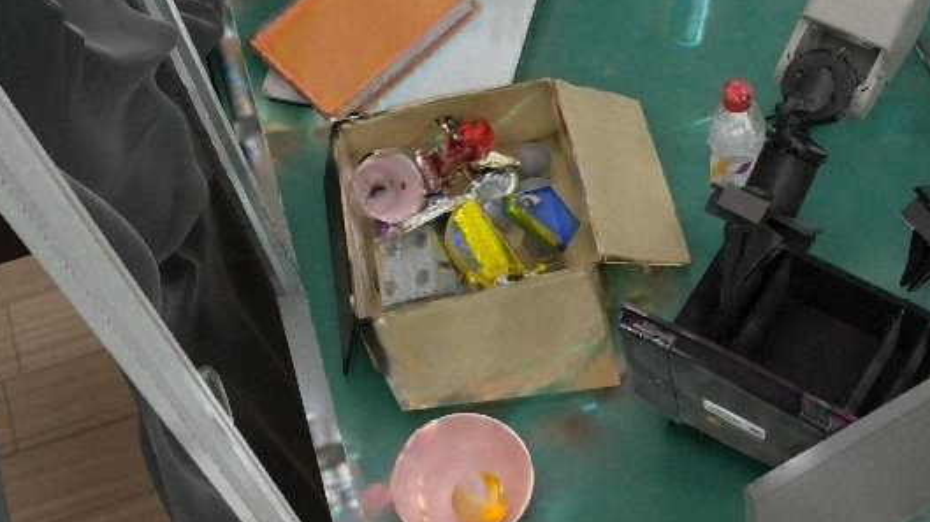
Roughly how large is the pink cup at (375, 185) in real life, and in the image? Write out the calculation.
Actual size ≈ 8.3 cm
Edge pixels: (348, 185), (423, 185)
Size in the image = 423 − 348 = 75 px
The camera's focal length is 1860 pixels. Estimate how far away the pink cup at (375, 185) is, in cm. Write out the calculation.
Depth = focal length × actual size / size in the image = 1860 × 8.3 / 75 = 205.8 cm
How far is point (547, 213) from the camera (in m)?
2.03
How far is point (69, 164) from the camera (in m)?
1.27
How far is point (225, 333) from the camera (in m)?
2.12
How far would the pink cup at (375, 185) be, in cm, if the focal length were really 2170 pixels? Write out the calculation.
Depth = focal length × actual size / size in the image = 2170 × 8.3 / 75 = 240.1 cm
